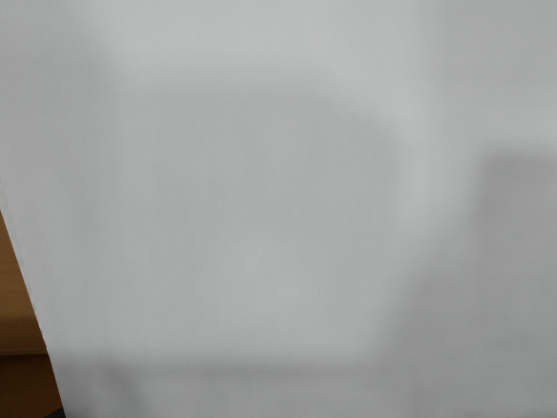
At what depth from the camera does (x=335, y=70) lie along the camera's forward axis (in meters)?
0.074

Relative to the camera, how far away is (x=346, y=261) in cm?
8.4

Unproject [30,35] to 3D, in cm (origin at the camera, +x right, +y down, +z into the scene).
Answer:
(-2.9, -2.1, 7.6)

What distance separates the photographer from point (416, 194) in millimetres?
79

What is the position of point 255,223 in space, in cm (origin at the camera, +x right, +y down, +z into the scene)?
(-0.3, 0.2, 8.3)

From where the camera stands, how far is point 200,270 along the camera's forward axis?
0.285ft

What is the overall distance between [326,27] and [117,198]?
3.7cm

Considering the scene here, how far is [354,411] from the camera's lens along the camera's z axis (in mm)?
95

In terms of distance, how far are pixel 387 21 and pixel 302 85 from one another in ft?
0.042

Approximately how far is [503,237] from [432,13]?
3.2 centimetres

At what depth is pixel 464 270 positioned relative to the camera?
0.271 feet

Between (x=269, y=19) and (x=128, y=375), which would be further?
(x=128, y=375)

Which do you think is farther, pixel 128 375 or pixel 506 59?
pixel 128 375

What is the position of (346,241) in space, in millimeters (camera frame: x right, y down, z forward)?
(10, 5, 83)

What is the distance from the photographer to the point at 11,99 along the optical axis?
80 mm

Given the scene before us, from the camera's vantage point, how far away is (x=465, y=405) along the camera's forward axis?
0.303 ft

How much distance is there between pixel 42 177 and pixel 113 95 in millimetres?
16

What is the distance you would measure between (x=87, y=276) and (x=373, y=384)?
4.8 centimetres

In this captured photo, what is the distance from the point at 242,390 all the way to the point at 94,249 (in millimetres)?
33

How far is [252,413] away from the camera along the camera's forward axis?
0.097 metres
